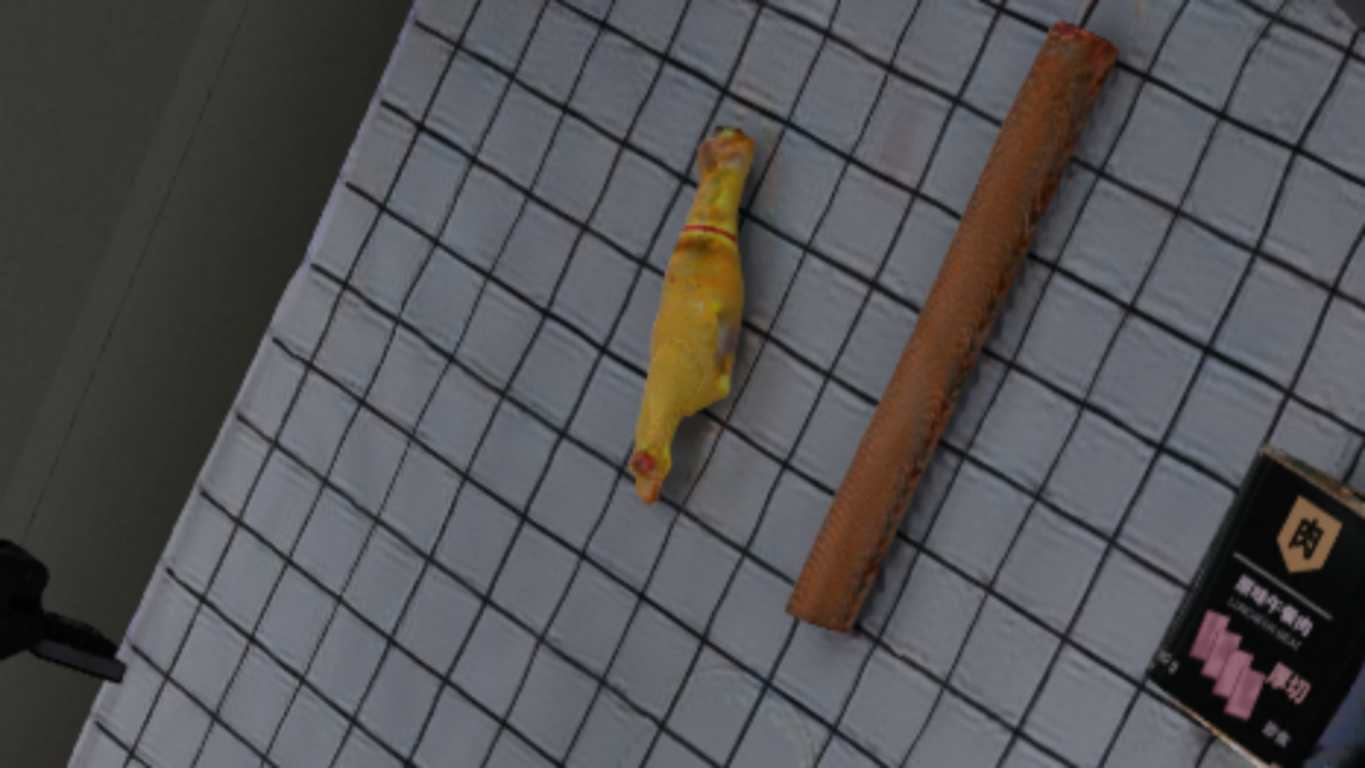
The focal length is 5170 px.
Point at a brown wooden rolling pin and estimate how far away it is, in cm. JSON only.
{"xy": [997, 227], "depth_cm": 190.6}
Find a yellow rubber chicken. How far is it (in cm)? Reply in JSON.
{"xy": [701, 338], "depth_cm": 202.5}
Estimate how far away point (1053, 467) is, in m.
1.887
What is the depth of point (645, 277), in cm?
210.2
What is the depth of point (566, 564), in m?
2.102
